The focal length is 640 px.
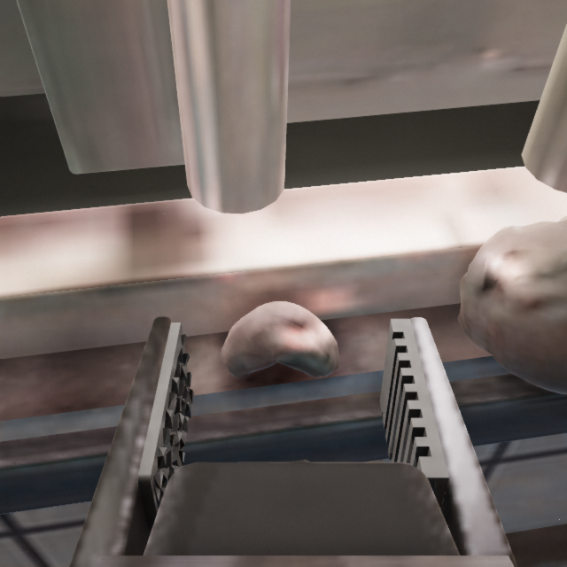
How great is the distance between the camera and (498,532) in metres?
0.09

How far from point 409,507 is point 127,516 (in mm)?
57

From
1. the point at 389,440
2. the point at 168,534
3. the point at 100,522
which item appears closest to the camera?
the point at 168,534

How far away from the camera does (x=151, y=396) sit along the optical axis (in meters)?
0.11

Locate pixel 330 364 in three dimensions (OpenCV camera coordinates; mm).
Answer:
(11, 19, 149)

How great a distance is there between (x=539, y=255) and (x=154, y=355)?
8.3 cm

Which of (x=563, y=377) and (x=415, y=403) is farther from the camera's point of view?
(x=563, y=377)

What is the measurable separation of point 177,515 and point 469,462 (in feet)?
0.21

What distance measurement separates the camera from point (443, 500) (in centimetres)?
10.1

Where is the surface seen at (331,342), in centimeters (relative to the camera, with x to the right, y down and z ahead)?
(1.1, 1.4, 15.1)

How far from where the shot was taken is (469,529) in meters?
0.09

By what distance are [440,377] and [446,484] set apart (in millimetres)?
22

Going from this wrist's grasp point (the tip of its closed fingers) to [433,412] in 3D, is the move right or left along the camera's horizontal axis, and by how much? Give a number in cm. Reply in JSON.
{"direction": "right", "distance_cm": 2.4}

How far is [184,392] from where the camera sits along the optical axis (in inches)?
5.19

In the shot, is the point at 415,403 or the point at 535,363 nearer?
the point at 415,403

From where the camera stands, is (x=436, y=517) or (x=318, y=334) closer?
(x=436, y=517)

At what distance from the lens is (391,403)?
5.06 inches

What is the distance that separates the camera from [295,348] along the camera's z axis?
145 mm

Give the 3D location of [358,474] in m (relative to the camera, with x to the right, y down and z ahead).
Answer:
(0.006, 0.017, 0.056)

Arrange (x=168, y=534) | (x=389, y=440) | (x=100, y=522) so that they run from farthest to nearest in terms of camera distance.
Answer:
(x=389, y=440)
(x=100, y=522)
(x=168, y=534)

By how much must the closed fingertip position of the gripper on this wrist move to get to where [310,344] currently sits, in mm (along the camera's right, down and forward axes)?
(5, -3, 10)

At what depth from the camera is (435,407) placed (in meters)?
0.11

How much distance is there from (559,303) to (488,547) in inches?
2.34

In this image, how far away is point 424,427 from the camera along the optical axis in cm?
10.7

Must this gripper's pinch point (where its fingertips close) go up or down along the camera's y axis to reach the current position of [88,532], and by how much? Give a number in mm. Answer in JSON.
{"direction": "down", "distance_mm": 19}

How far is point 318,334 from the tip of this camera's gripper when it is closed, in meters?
0.01
